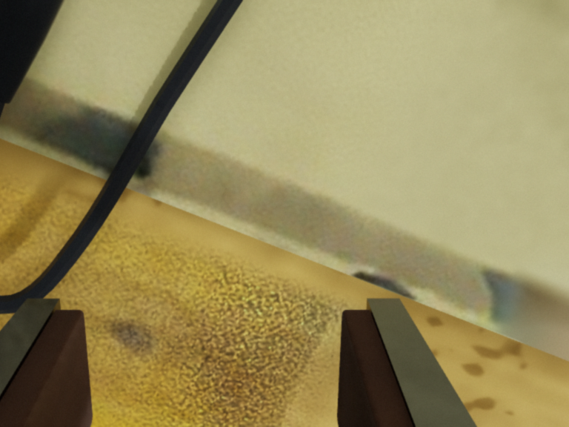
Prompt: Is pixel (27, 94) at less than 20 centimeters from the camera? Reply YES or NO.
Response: YES

